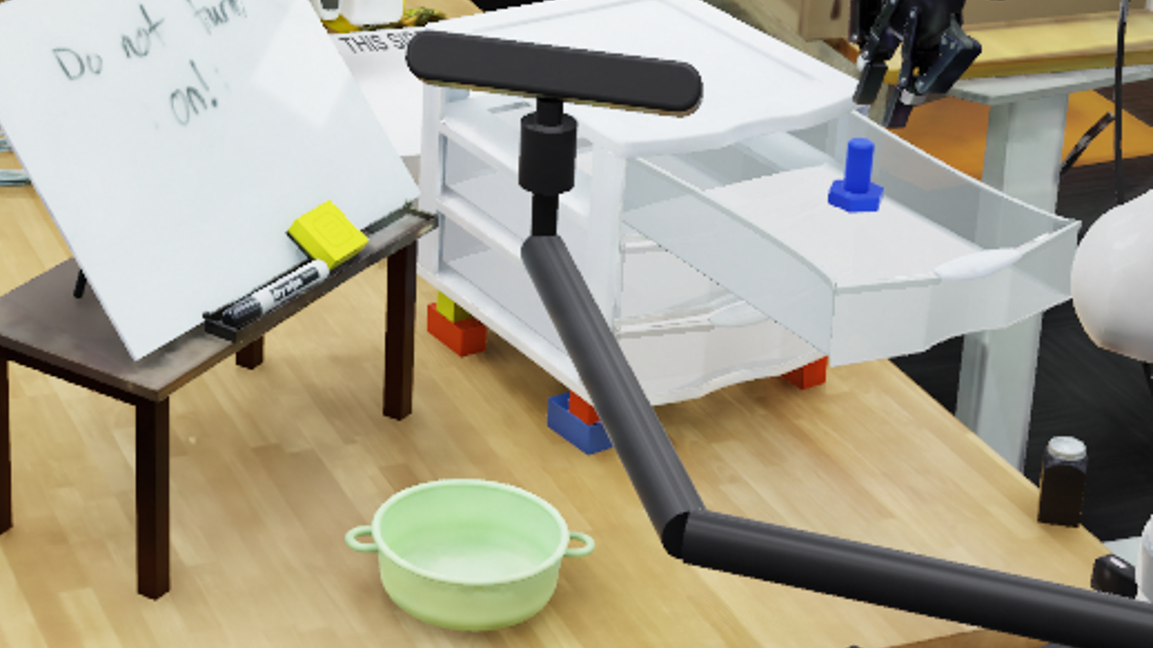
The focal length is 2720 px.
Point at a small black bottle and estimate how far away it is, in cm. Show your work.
Pixel: (1065, 473)
Endpoints: (1057, 525), (1068, 436)
Size in pixels = √((1068 − 1057)² + (525 − 436)²) = 90 px
Physical size ≈ 7.6 cm
Depth = focal length × physical size / size in pixels = 2720 × 7.6 / 90 = 229.7 cm
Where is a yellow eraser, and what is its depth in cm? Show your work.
Pixel: (314, 232)
Endpoints: (304, 214), (350, 260)
Size in pixels = √((350 − 304)² + (260 − 214)²) = 65 px
Physical size ≈ 5.5 cm
Depth = focal length × physical size / size in pixels = 2720 × 5.5 / 65 = 230.2 cm
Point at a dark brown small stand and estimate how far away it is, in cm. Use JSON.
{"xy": [25, 332], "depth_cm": 215.3}
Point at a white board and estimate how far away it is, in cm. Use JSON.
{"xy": [143, 174], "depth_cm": 217.8}
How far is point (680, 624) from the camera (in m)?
2.134
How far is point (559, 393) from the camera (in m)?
2.484
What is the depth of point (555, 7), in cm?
253.8
